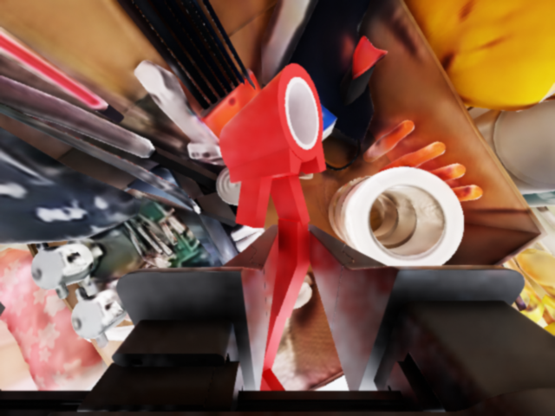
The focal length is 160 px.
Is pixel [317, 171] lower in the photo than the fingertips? no
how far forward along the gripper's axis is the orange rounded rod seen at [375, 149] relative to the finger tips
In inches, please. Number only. 2.9
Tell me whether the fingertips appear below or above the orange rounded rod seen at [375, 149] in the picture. below
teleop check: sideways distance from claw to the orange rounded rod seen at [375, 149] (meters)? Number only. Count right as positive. 0.087
